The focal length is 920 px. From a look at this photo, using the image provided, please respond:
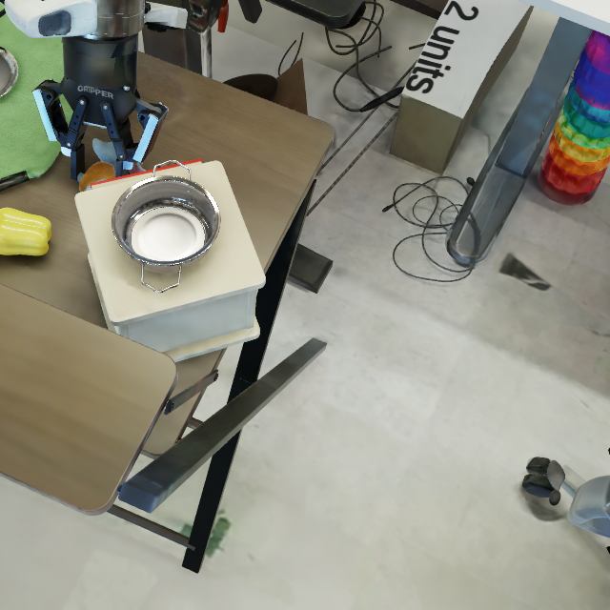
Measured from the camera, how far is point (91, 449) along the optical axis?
753 mm

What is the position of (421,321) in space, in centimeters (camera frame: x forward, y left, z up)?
(176.1, -22.5, -3.2)

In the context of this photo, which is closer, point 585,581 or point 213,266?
point 213,266

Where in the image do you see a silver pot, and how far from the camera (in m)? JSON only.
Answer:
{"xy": [162, 206], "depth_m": 0.885}

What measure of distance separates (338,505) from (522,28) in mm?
1130

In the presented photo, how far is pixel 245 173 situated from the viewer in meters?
1.047

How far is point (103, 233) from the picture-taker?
866 millimetres

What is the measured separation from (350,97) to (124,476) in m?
1.416

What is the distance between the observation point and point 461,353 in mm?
1736

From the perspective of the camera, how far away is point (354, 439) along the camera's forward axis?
1641 mm

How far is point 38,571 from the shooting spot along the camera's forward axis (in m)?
1.500

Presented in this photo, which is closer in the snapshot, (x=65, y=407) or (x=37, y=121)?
(x=65, y=407)

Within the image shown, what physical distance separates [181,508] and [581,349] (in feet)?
2.659

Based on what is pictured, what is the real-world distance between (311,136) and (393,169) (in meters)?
0.870

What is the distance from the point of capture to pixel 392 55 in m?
2.074

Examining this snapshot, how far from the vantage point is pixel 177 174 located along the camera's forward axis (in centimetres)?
90.6

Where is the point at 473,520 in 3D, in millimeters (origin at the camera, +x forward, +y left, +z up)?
(1586, -292, -374)

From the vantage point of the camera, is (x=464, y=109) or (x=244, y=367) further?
(x=464, y=109)
